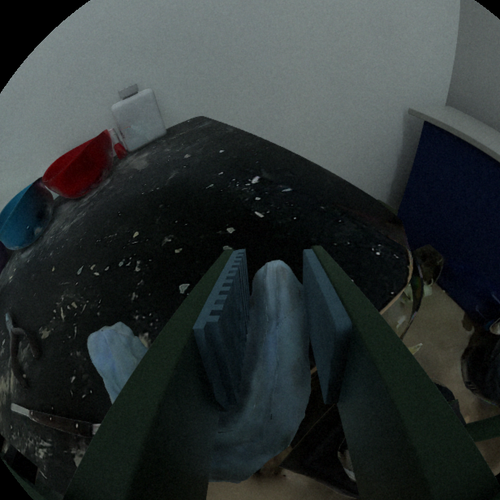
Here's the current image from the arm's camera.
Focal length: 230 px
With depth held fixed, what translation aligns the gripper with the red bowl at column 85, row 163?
left 10.0 inches, then up 3.7 inches
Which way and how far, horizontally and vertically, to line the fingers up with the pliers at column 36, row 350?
left 8.2 inches, then down 2.7 inches
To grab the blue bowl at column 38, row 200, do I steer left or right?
left
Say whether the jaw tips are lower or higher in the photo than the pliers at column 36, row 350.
higher
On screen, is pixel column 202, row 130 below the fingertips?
no
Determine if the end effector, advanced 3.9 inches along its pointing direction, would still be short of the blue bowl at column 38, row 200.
yes
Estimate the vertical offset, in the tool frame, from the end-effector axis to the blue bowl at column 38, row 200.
up 2.4 inches
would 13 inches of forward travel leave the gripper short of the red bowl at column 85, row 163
no
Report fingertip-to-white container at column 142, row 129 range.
16.0 inches
